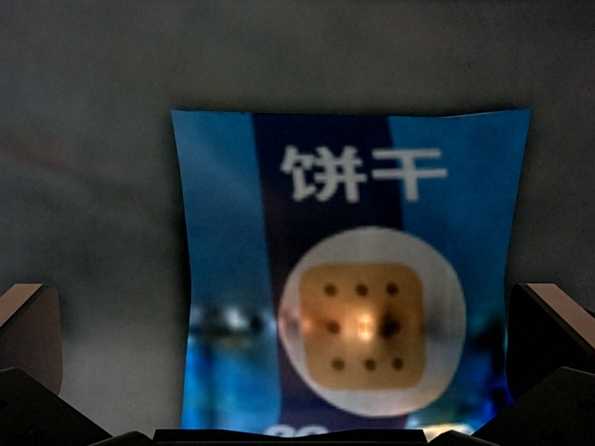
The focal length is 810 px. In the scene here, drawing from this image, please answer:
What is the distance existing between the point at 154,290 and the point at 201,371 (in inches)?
0.77

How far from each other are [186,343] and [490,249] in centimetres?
6.6

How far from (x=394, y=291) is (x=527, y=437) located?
0.08 meters

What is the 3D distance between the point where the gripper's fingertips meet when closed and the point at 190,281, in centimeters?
2.2

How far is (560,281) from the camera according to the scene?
0.17 m

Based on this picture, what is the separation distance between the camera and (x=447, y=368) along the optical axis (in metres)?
0.16

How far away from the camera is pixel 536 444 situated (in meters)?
0.08

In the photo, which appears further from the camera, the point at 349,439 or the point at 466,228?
the point at 466,228

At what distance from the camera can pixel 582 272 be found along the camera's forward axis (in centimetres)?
16.8

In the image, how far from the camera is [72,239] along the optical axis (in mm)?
164

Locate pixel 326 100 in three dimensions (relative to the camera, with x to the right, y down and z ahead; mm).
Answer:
(6, -24, 159)

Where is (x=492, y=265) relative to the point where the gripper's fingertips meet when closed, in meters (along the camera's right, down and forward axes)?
(0.042, -0.011, 0.003)

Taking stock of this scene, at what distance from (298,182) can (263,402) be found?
0.04m

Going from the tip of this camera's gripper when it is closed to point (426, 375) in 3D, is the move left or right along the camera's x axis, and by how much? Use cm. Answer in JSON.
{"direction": "right", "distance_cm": 2.8}

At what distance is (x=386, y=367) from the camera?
0.16m

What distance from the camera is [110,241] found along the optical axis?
164mm

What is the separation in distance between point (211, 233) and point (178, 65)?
0.03m

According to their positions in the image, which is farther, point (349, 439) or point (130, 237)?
point (130, 237)

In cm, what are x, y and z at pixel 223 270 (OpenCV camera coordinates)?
(-1.5, 1.0, 16.1)

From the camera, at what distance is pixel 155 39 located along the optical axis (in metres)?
0.16

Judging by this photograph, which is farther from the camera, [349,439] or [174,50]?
[174,50]

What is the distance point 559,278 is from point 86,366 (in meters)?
0.10

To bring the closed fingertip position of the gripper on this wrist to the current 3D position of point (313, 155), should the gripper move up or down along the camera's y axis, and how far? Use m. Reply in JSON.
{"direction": "up", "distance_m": 0.033}

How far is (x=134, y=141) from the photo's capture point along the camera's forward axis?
0.16 metres

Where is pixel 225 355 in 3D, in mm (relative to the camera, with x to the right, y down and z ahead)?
(-15, 27, 164)
